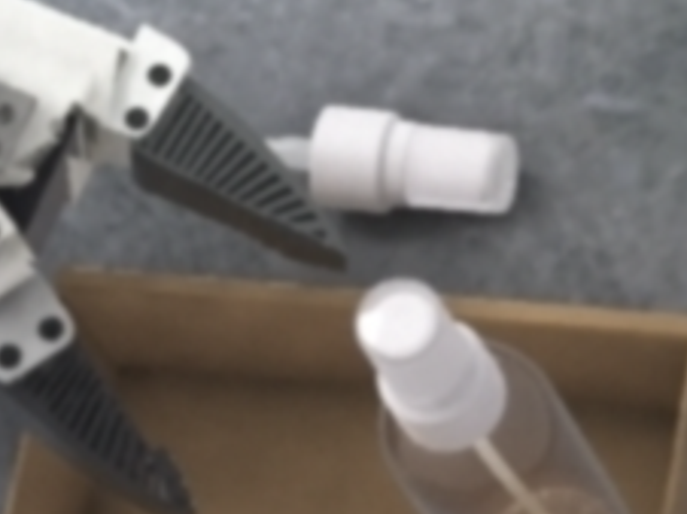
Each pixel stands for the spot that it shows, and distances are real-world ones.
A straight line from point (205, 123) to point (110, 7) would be 137 millimetres long.
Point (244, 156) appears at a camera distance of 1067 millimetres.
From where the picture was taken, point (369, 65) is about 1179 millimetres away.
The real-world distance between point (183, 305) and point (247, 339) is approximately 20 millimetres.
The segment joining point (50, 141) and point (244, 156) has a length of 42 millimetres.
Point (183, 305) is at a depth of 1117 millimetres.
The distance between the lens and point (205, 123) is 1074 millimetres.
